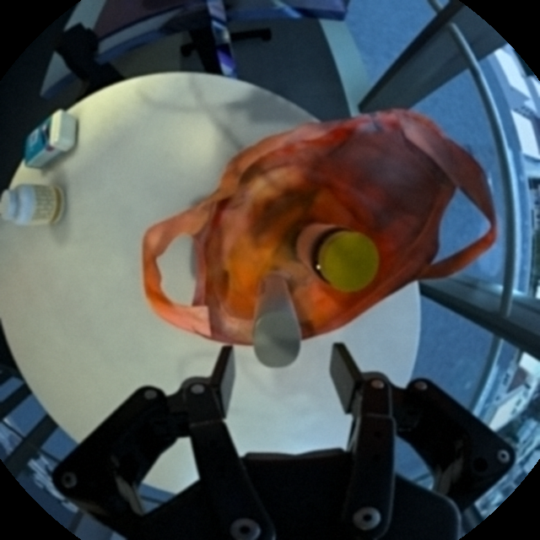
Query: how far is the white cylindrical container at (277, 288) from the dark bottle at (315, 240) in real life
Roughly is fine.
Result: 2 in
Query: depth of point (287, 457)
a. 2 in
b. 1 in
Result: a
Query: If you measured from the camera, would the white cylindrical container at (277, 288) or the orange-red bag at (298, 171) be closer?
a. the white cylindrical container
b. the orange-red bag
Result: a
Query: Could you tell me how far apart the orange-red bag at (298, 171) and the white bottle at (28, 212) really are?
a. 13 in
b. 7 in
Result: a
Query: Which one is closer to the lens, point (373, 360) or point (428, 220), in this image?
a. point (428, 220)
b. point (373, 360)
Result: a
